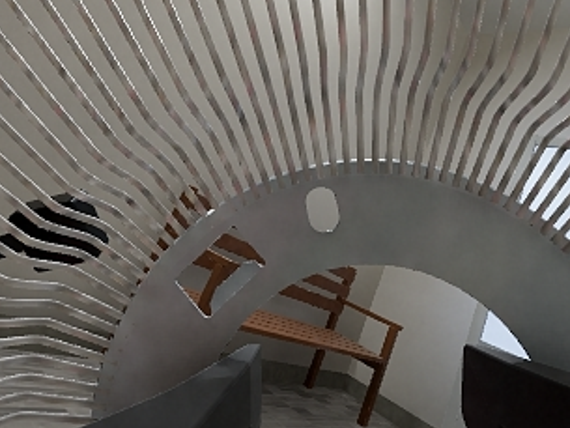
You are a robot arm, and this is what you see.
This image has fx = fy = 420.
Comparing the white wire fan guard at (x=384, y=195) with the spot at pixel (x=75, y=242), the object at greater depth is the spot at pixel (x=75, y=242).
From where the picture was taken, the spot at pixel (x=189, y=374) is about 8cm away.
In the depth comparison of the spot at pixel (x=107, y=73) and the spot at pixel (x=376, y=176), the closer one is the spot at pixel (x=376, y=176).
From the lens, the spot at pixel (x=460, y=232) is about 7cm away.
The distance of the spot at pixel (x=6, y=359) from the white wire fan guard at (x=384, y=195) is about 7cm.
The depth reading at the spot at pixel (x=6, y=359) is 7cm.
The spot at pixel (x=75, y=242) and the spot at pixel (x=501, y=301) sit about 25cm from each other.
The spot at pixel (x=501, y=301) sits 7cm from the camera.
